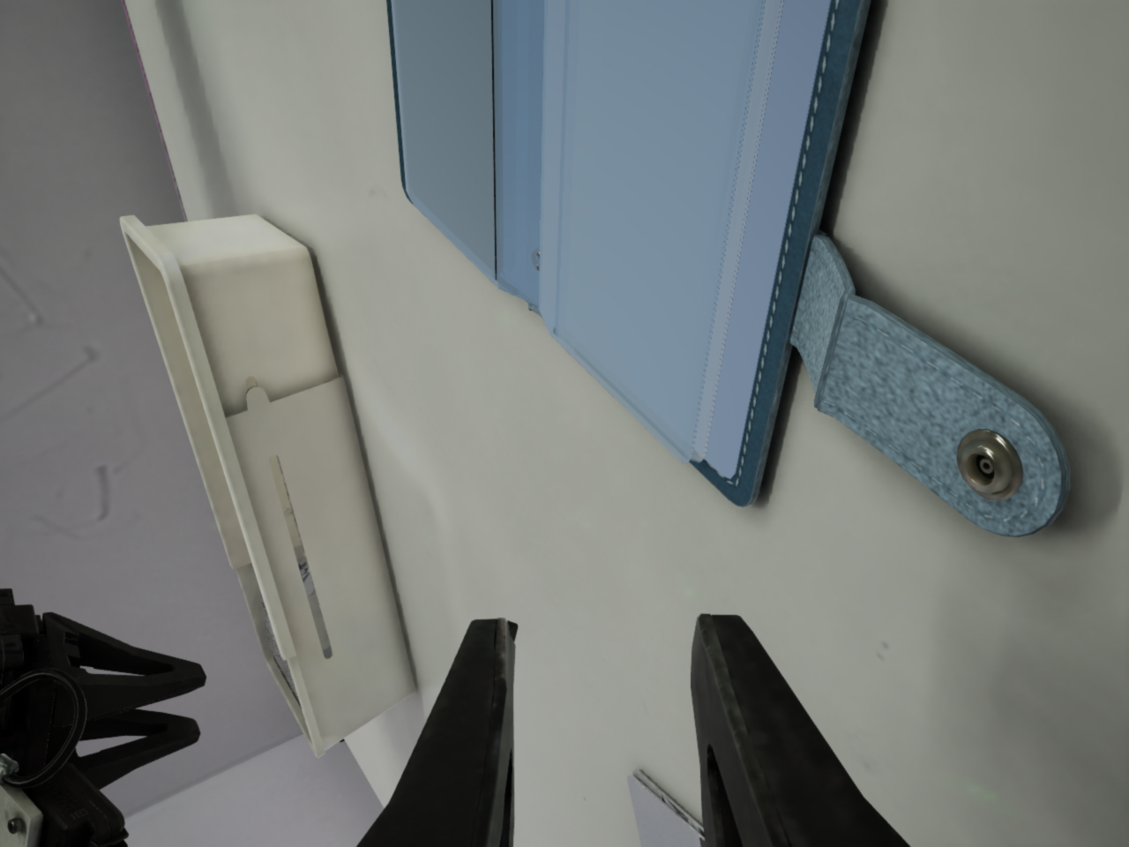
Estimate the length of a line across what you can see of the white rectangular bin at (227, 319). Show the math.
Physical span ≈ 26.6 cm
Edges: (208, 219), (370, 720)
Apparent span = √((370 − 208)² + (720 − 219)²) = 527 px
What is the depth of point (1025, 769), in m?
0.155
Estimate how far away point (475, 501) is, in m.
0.341
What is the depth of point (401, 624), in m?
0.505
